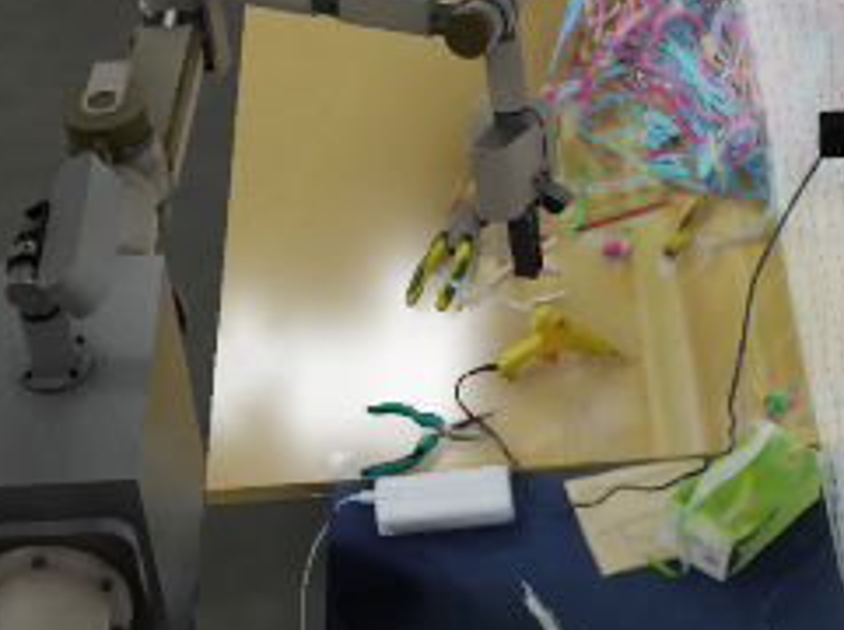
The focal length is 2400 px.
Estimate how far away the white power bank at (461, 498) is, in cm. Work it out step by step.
Real size ≈ 15.2 cm
Opposite edges: (374, 507), (510, 493)
Size in the image = √((510 − 374)² + (507 − 493)²) = 137 px
Distance = focal length × real size / size in the image = 2400 × 15.2 / 137 = 266.3 cm
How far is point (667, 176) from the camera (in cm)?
309.3
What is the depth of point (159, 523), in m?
1.987
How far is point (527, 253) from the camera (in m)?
2.598
